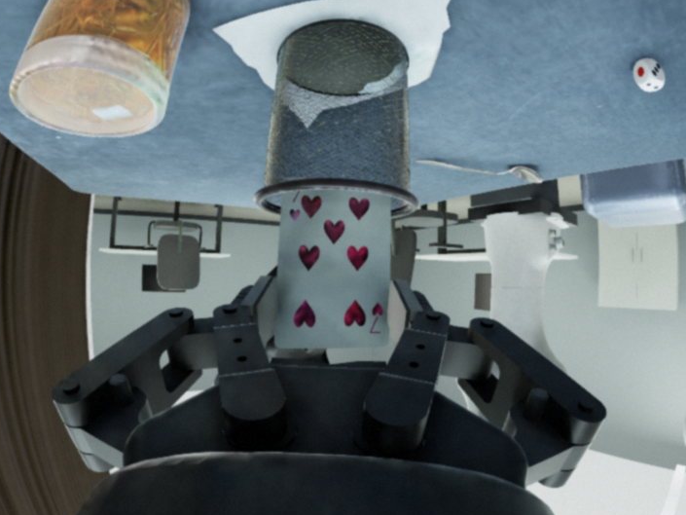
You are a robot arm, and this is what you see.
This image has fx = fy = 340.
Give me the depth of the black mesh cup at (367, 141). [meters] I'd estimate 0.145 m.
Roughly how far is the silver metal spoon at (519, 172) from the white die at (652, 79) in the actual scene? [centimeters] Roughly 26.4 cm in a straight line.
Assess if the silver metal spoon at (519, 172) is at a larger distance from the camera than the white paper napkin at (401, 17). Yes
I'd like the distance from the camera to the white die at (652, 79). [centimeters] 12.1 cm, roughly.
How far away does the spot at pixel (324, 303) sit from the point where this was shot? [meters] The depth is 0.160 m.
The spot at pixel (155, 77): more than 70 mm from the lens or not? Yes
